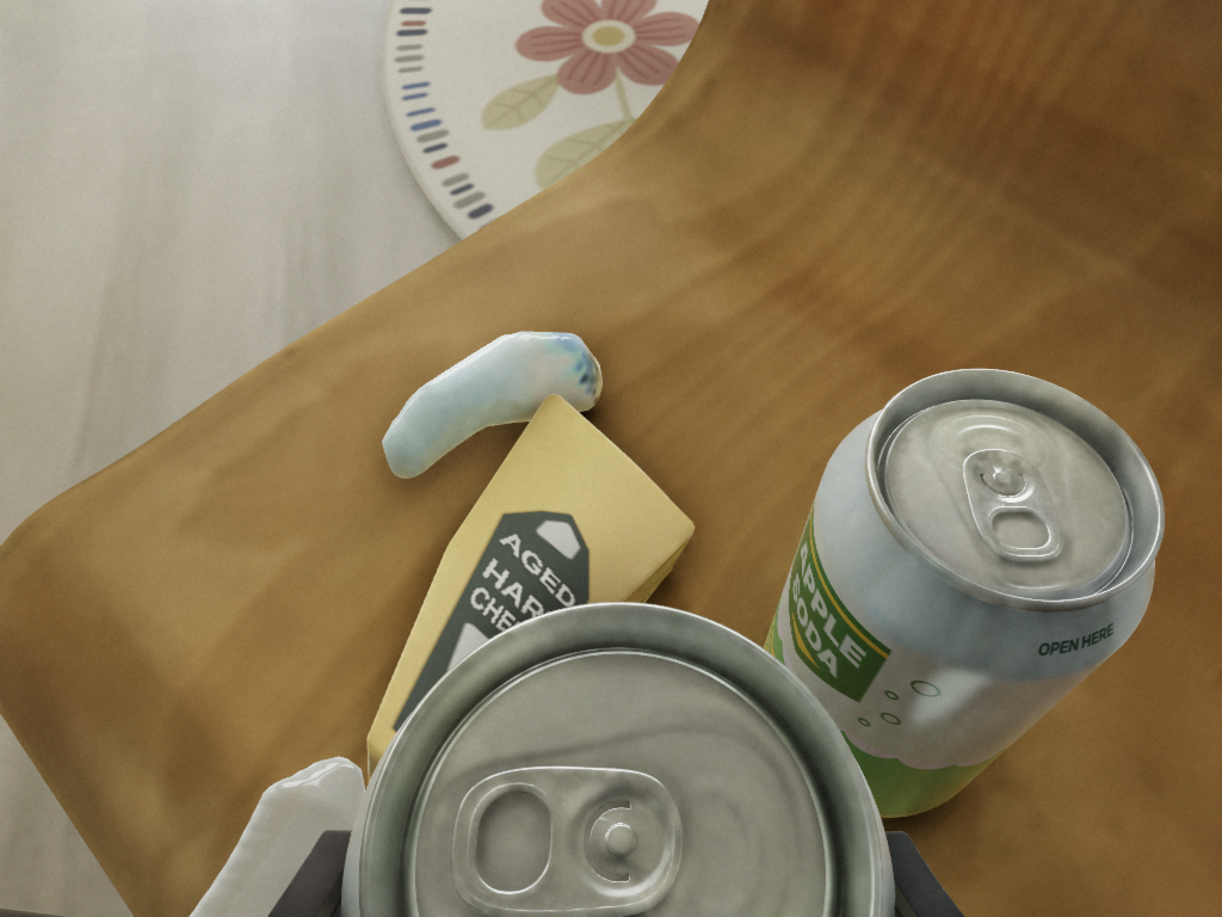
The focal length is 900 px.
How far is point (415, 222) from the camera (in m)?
1.173
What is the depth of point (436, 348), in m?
0.333
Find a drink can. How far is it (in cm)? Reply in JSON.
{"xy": [998, 492], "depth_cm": 17.2}
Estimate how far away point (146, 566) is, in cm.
28.5
